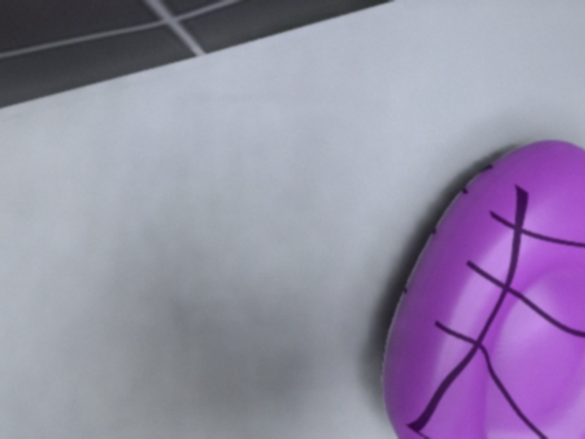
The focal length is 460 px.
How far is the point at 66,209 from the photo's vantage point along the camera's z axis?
253 millimetres

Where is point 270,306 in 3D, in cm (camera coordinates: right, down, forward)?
(-1.2, 4.7, 24.9)

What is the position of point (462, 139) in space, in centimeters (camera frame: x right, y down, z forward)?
(8.8, -4.1, 23.6)

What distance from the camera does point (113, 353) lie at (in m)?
0.257

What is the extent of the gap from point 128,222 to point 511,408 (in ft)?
0.686

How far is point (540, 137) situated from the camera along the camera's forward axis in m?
0.233

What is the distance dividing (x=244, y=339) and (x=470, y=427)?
0.119m

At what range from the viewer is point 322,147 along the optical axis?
0.241 meters

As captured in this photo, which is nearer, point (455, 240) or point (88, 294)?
point (455, 240)

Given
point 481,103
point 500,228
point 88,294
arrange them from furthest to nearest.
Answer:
point 88,294 > point 481,103 > point 500,228

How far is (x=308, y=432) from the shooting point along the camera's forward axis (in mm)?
254

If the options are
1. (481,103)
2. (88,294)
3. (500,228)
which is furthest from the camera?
(88,294)

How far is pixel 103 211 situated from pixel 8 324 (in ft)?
0.271

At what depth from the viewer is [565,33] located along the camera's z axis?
228 millimetres

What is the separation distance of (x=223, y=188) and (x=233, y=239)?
2.7 cm

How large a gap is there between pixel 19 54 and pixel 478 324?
0.221m

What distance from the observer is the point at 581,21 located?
227 millimetres

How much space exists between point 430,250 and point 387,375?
2.44 inches

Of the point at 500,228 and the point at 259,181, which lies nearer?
the point at 500,228

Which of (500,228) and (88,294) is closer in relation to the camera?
(500,228)

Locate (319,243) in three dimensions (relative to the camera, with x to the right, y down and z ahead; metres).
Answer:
(0.015, 0.013, 0.245)

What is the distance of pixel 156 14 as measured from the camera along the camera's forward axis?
0.183 meters

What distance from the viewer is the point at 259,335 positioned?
0.824 feet
